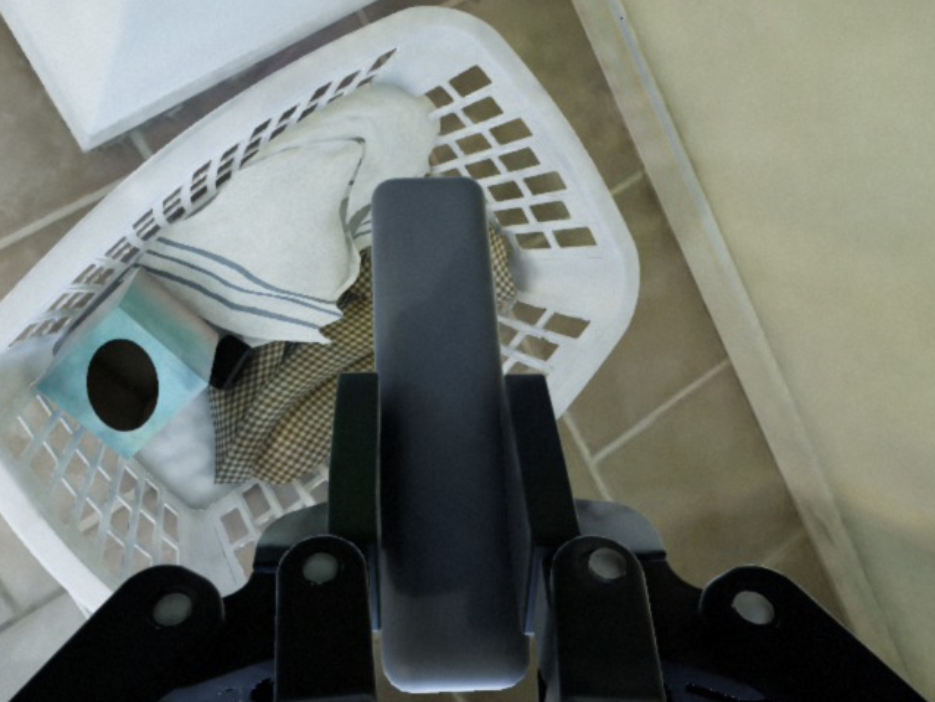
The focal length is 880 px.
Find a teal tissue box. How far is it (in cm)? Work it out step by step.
Location: (154, 359)
Edge pixels: (81, 424), (186, 306)
Size in pixels = √((186 - 81)² + (424 - 306)²) = 158 px
Actual size ≈ 16.0 cm
Depth = focal length · actual size / size in pixels = 880 · 16.0 / 158 = 89.1 cm
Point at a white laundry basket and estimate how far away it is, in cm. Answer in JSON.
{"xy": [436, 38], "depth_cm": 82.7}
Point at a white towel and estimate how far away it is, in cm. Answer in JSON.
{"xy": [232, 250], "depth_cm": 89.1}
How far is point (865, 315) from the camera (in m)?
0.98
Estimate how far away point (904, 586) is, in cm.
119.1
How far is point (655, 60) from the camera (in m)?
1.06
